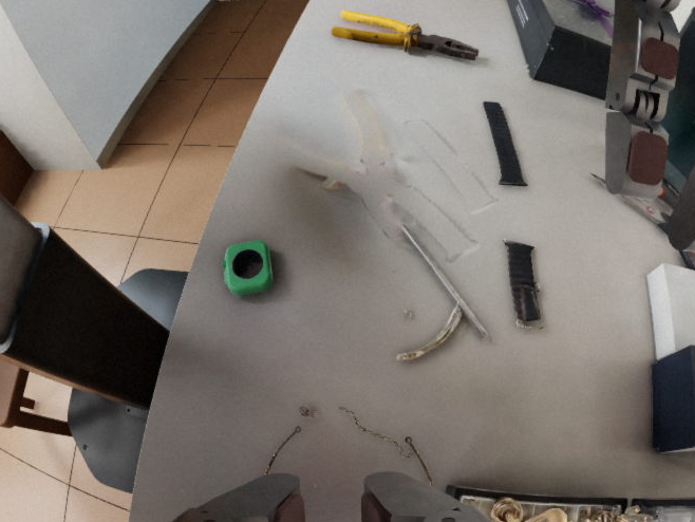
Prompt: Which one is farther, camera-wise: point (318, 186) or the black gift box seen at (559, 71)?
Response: I'd go with the black gift box seen at (559, 71).

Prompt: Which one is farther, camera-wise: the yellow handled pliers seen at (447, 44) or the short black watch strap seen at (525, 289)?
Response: I'd go with the yellow handled pliers.

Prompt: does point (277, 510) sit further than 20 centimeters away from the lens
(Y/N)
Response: N

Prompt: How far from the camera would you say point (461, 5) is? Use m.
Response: Looks like 0.580 meters.

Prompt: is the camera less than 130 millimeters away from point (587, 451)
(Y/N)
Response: N

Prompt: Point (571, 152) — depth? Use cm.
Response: 41.8 centimeters.

